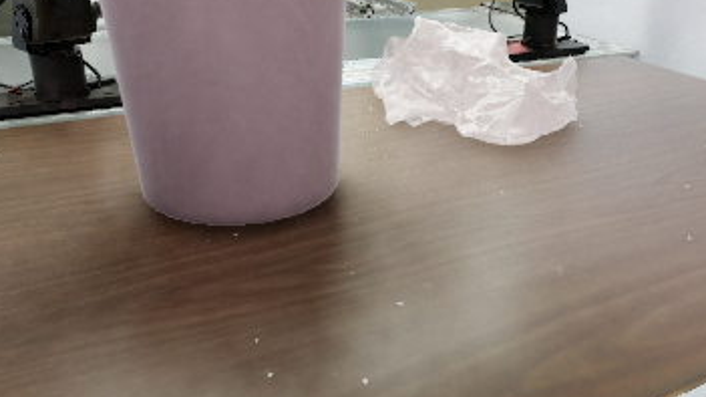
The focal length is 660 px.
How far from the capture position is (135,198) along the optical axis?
2.126ft

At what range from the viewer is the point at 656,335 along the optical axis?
1.447 ft

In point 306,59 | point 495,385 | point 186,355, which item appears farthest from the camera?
point 306,59

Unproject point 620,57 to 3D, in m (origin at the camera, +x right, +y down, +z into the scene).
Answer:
(0.503, -0.265, 1.199)

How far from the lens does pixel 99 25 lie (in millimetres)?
1369

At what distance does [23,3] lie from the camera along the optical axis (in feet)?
2.675

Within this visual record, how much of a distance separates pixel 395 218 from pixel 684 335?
0.264 metres

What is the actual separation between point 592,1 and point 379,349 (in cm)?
115.9

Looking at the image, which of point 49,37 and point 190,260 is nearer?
point 190,260

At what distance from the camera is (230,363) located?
0.425m

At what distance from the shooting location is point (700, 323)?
1.484 feet

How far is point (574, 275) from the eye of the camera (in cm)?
51.3

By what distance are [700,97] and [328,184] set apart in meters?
0.659

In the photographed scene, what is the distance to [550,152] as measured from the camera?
0.757m

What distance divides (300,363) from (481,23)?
1.224 meters

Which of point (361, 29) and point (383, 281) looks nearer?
point (383, 281)

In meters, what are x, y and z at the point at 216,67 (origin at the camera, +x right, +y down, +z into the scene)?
(-0.105, -0.102, 0.521)
